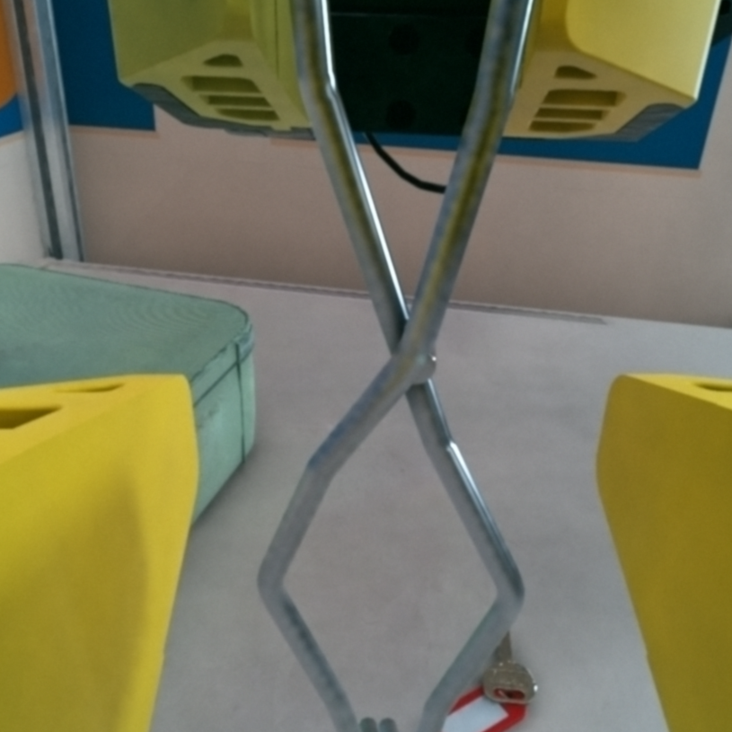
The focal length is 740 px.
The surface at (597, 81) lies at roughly 98 mm from the camera.
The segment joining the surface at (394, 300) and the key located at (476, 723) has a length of 281 mm.
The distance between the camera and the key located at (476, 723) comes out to 326 mm.
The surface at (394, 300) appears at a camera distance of 104 mm.
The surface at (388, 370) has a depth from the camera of 105 mm.
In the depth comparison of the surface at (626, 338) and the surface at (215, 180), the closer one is the surface at (626, 338).
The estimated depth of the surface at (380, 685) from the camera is 344 mm.
